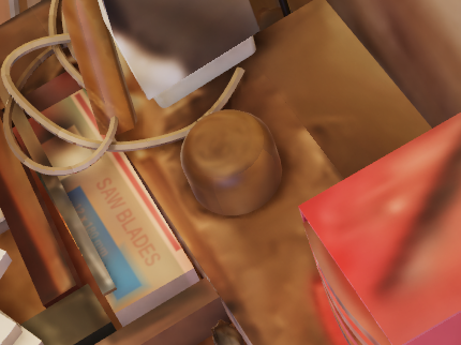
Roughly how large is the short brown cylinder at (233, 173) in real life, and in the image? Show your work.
True size ≈ 8.2 cm
Edges: (214, 112), (247, 213)
Size in the image = √((247 - 214)² + (213 - 112)²) = 106 px
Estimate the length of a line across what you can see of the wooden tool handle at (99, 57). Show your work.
True size ≈ 3.4 cm
Edges: (78, 64), (117, 52)
Size in the image = √((117 - 78)² + (64 - 52)²) = 41 px
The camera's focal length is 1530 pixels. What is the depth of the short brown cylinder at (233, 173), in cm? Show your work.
Distance from the camera = focal length · true size / size in the image = 1530 · 8.2 / 106 = 118.4 cm
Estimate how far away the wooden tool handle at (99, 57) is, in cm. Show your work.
Distance from the camera = focal length · true size / size in the image = 1530 · 3.4 / 41 = 126.9 cm
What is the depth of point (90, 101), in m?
1.241
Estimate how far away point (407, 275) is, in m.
1.005
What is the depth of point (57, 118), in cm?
127.7
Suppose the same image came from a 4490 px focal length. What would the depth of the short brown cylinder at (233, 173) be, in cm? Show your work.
Distance from the camera = focal length · true size / size in the image = 4490 · 8.2 / 106 = 347.3 cm
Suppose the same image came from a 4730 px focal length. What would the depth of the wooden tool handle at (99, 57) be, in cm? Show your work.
Distance from the camera = focal length · true size / size in the image = 4730 · 3.4 / 41 = 392.2 cm
